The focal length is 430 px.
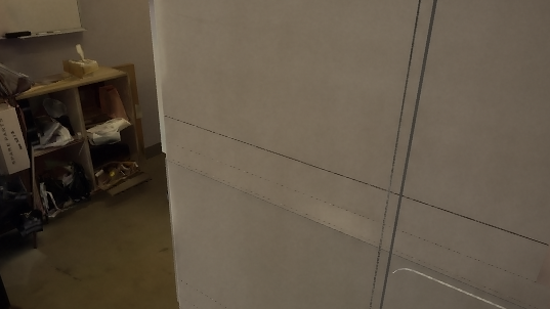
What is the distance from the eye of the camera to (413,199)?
0.372 m

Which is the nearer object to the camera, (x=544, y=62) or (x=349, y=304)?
(x=544, y=62)

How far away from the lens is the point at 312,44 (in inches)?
15.05

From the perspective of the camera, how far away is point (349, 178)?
0.405 meters

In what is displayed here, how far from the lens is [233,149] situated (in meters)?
0.489

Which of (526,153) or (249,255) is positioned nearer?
(526,153)

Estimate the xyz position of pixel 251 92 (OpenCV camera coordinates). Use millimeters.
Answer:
(-24, -64, 444)

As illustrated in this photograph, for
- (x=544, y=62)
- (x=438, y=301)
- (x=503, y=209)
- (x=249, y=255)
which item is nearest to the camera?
(x=544, y=62)

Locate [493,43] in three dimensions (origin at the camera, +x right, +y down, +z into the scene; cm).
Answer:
(15.3, -7.8, 29.5)

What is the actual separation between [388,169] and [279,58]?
0.147m

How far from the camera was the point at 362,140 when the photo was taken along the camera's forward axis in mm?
384

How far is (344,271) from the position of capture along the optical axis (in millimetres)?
448

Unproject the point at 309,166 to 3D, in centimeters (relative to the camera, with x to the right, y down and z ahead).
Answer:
(3.5, 1.2, 43.0)

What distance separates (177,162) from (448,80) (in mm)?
356

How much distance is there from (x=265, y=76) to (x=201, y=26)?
9.5 cm

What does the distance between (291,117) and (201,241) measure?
0.255 m

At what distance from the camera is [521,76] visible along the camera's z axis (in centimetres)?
29.1

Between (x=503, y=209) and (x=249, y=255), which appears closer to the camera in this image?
(x=503, y=209)

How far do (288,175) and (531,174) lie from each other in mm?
226

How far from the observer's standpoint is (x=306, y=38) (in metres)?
0.384

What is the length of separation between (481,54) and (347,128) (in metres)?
0.129

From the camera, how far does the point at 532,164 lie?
0.304 meters

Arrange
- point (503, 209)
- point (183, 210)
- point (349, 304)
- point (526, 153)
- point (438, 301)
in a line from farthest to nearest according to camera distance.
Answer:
1. point (183, 210)
2. point (349, 304)
3. point (438, 301)
4. point (503, 209)
5. point (526, 153)
